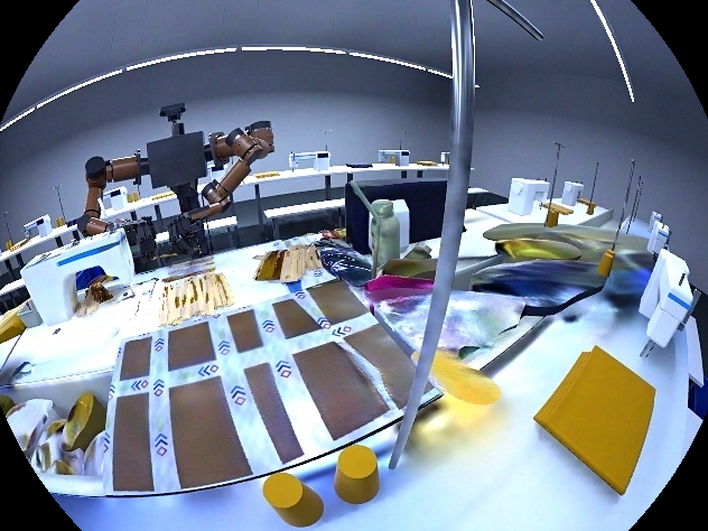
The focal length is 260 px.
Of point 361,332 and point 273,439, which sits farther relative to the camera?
point 361,332

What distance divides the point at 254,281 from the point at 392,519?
0.726 meters

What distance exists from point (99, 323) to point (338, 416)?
2.632ft

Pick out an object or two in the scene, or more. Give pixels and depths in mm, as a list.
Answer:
- white sewing machine [59,298]: 480 mm
- brown taped cardboard sheet [343,384]: 457 mm

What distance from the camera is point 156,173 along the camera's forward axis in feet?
3.599

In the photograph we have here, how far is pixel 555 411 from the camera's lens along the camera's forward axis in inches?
12.23

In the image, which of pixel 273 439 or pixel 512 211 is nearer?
pixel 273 439

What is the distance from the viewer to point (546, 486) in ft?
0.744

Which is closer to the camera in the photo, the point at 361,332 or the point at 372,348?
the point at 372,348

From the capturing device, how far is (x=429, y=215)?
105.1 cm

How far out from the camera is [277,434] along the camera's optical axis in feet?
1.174

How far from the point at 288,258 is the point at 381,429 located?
660 millimetres

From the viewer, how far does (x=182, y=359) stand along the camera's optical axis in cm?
48.2

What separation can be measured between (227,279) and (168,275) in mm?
283

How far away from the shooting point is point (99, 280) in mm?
1161

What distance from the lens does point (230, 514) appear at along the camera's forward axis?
0.222 metres

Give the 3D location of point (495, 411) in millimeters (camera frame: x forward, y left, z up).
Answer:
(381, -258, -267)

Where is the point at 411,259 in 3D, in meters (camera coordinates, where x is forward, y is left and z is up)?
(0.767, -0.171, 0.018)
